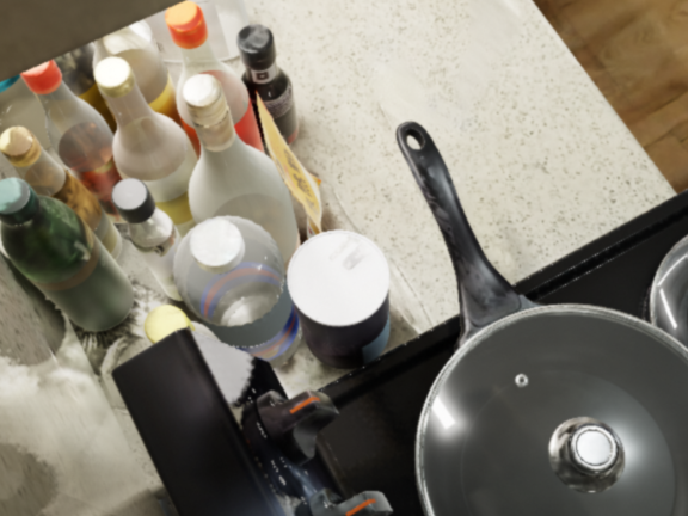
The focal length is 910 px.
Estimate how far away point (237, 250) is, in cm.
69.6
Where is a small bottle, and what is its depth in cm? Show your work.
Position in the image: (140, 206)
Edge pixels: (137, 250), (174, 225)
Size in the image = √((174 - 137)² + (250 - 225)²) = 45 px
Real size ≈ 3.8 cm
Depth = focal length · real size / size in the image = 910 · 3.8 / 45 = 76.8 cm
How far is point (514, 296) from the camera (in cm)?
78.6
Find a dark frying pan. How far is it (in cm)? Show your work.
Position in the image: (499, 295)
Edge pixels: (397, 127), (497, 321)
Size in the image = √((497 - 397)² + (321 - 127)²) = 218 px
Real size ≈ 19.1 cm
Depth = focal length · real size / size in the image = 910 · 19.1 / 218 = 79.7 cm
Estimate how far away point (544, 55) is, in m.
1.009
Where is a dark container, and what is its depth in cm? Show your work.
Position in the image: (352, 313)
Edge pixels: (292, 299), (389, 299)
Size in the image = 389 - 292 = 97 px
Real size ≈ 8.2 cm
Depth = focal length · real size / size in the image = 910 · 8.2 / 97 = 76.9 cm
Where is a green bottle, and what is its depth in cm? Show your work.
Position in the image: (78, 290)
Edge pixels: (31, 280), (87, 224)
Size in the image = √((87 - 31)² + (280 - 224)²) = 79 px
Real size ≈ 6.5 cm
Depth = focal length · real size / size in the image = 910 · 6.5 / 79 = 74.9 cm
